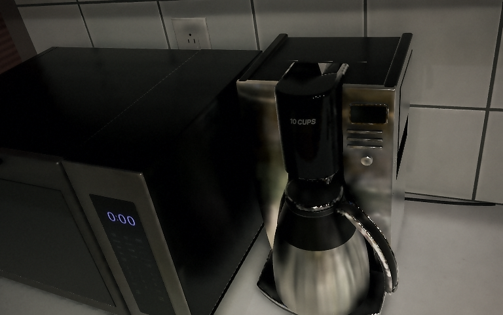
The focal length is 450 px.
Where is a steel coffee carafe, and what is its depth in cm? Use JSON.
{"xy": [330, 246], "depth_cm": 62.9}
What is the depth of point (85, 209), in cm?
60.9
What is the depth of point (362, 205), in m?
0.66
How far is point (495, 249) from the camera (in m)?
0.77
